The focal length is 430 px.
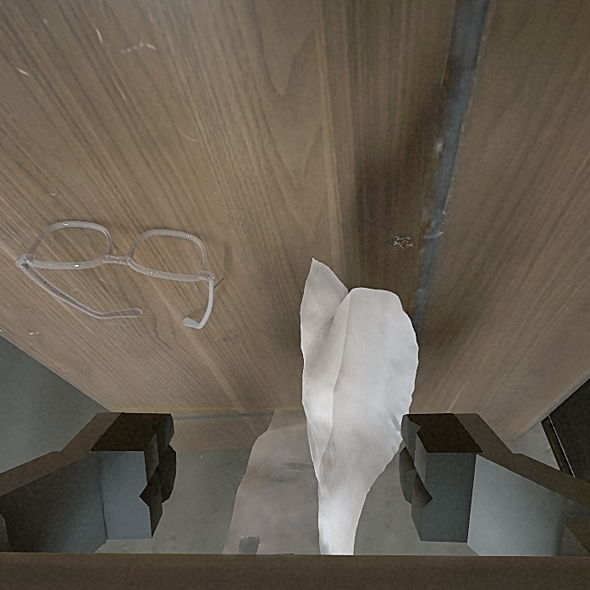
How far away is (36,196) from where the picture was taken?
320 mm

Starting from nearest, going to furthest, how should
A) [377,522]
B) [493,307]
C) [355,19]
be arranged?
[355,19], [493,307], [377,522]

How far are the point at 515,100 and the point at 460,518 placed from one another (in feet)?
0.865

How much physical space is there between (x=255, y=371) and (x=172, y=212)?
0.991ft

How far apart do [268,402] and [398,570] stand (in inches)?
26.12

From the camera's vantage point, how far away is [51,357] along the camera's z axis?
54.3 cm

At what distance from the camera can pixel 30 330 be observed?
485 millimetres

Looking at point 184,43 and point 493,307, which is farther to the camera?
point 493,307

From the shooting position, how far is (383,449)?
0.416ft

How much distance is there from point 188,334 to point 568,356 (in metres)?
0.477

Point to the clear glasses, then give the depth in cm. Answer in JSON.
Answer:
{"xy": [82, 248], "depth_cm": 32.2}

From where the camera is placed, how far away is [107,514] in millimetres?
75

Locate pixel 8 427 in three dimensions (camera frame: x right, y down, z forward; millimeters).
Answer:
(-685, 318, 1013)

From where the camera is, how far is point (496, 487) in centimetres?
6.9

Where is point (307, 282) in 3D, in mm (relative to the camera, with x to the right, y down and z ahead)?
(6, -6, 212)

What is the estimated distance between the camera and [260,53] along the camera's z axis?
0.777 ft

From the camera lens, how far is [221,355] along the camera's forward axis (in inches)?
21.31

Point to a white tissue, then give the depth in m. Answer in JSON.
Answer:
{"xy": [373, 332], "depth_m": 0.132}

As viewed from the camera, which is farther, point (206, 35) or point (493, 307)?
point (493, 307)
